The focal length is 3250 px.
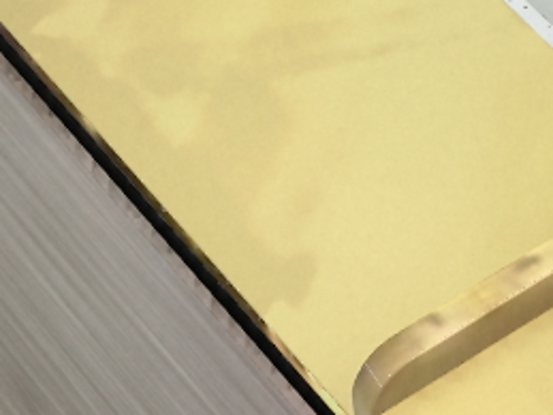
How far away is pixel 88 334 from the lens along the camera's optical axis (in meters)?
1.306

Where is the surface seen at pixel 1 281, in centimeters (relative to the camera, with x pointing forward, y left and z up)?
(139.3, 11.8, -3.2)

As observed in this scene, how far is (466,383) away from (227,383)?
0.412 feet

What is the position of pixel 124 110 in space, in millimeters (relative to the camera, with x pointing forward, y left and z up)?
(1183, 55, 35)

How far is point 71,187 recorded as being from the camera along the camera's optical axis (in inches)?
47.77

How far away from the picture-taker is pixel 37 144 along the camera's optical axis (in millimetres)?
1225

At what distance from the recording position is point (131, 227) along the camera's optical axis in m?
1.170

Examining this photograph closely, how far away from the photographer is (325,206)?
3.762 ft

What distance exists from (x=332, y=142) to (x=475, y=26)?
7.4cm

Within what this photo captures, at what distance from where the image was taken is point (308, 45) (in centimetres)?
119.5

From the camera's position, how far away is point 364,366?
106.1 cm

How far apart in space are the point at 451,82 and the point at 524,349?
13.9 centimetres

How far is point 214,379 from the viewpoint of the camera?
117.7 cm

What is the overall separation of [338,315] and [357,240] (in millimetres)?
33

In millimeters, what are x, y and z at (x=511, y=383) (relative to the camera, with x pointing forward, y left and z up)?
(1067, -77, -58)

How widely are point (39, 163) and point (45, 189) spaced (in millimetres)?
15

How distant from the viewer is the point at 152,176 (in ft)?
3.813
